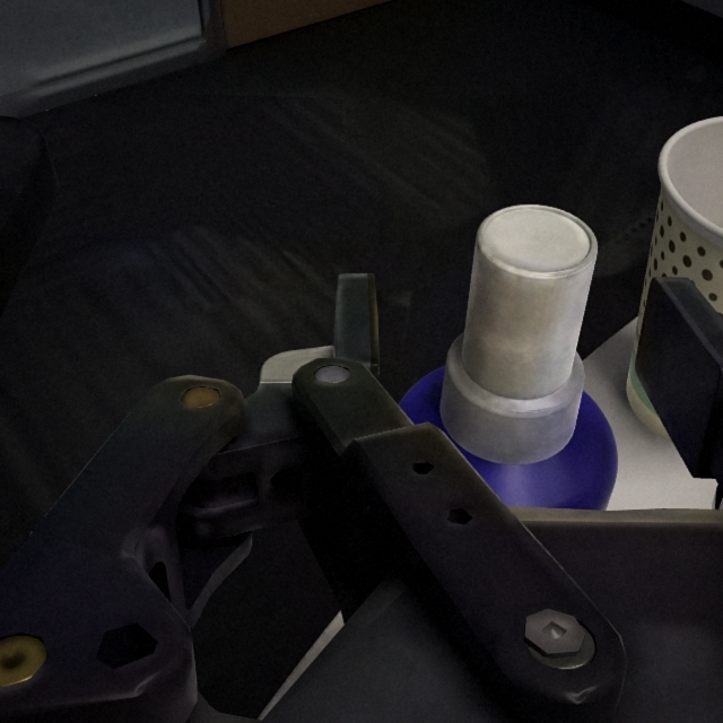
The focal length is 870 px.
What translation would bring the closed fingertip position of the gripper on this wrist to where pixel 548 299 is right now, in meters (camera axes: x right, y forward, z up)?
(0.004, -0.024, 0.001)

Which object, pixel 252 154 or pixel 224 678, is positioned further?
pixel 252 154

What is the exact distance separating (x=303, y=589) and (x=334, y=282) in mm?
619

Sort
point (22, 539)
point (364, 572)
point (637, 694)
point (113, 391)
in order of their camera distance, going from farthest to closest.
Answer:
point (113, 391)
point (22, 539)
point (364, 572)
point (637, 694)

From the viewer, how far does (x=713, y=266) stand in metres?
0.293

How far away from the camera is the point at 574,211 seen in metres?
1.716

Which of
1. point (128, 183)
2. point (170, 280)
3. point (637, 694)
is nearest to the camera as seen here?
point (637, 694)

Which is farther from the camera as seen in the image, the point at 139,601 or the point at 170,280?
the point at 170,280

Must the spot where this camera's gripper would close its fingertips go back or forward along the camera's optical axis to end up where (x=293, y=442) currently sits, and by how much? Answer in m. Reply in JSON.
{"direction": "back", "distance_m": 0.052}

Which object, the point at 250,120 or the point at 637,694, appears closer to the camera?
the point at 637,694

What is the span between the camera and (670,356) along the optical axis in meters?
0.154

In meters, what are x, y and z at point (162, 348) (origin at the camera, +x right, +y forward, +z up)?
(-0.332, 1.440, 0.022)

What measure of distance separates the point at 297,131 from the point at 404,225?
41.9cm

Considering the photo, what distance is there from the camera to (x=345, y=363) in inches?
5.02

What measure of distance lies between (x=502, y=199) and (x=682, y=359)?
64.82 inches

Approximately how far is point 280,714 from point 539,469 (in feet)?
0.356

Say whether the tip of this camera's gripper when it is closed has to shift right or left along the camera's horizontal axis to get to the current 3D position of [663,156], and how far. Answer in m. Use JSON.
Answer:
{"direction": "right", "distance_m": 0.080}

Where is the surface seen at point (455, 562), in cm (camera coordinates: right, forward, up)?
(0.9, 8.5, -2.0)

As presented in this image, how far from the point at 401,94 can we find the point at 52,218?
862mm

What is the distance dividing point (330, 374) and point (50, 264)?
1589 mm

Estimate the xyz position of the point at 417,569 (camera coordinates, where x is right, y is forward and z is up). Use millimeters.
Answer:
(6, 89, -21)

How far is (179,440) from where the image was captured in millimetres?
111

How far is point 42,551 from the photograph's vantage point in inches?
3.61

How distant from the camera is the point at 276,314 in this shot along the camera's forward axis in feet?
4.921

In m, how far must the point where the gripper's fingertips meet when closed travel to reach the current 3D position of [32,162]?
0.159

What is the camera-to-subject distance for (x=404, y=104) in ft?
6.624

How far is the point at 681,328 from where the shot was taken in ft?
0.492
